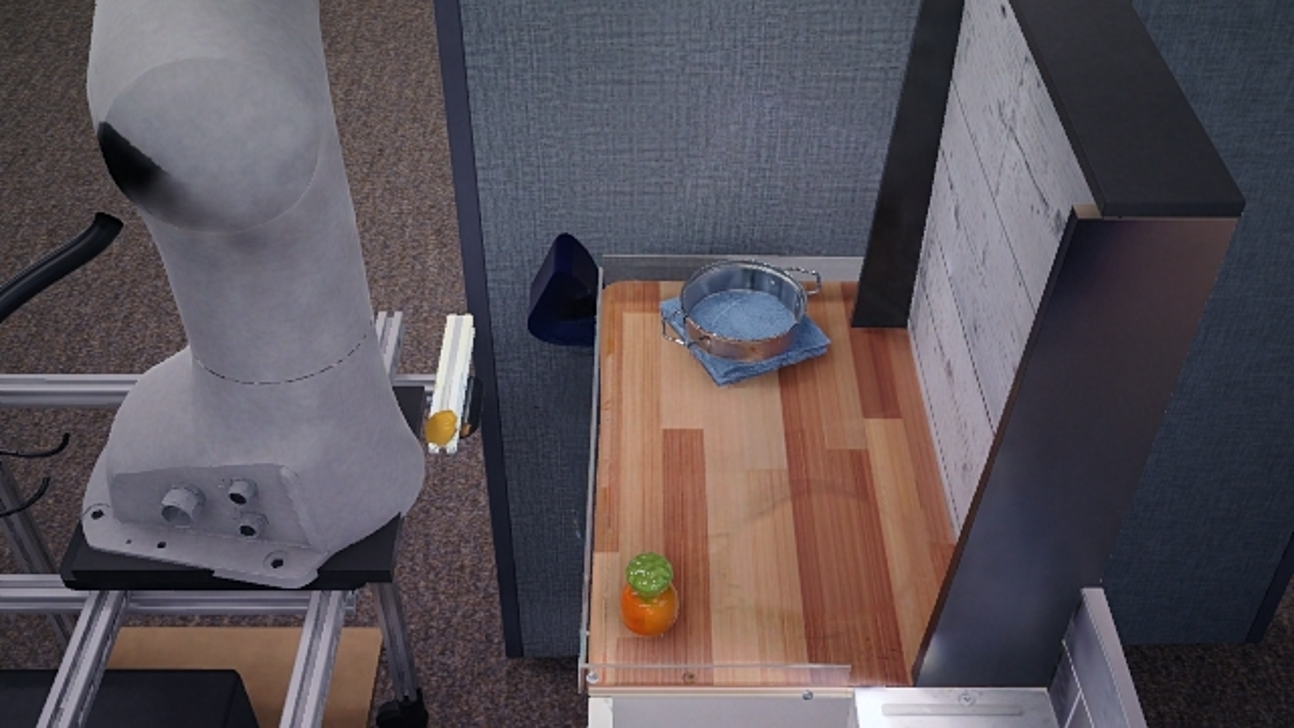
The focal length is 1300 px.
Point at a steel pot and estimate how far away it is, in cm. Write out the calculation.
Pixel: (781, 282)
Edges: (679, 300), (800, 319)
Size in pixels = √((800 - 679)² + (319 - 300)²) = 122 px
Real size ≈ 9.8 cm
Distance = focal length × real size / size in pixels = 1300 × 9.8 / 122 = 104.4 cm
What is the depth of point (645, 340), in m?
1.025
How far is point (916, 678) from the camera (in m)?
0.785
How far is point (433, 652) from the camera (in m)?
1.438
